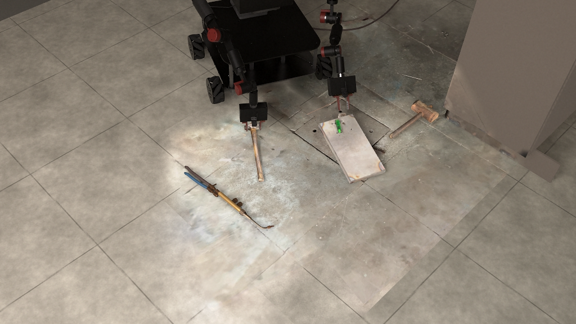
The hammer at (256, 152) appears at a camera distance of 3.06 metres.
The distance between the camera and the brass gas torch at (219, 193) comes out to 2.86 metres.
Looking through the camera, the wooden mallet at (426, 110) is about 3.26 metres away.
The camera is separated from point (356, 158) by 3.03 metres.
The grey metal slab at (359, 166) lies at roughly 3.01 metres from the camera.
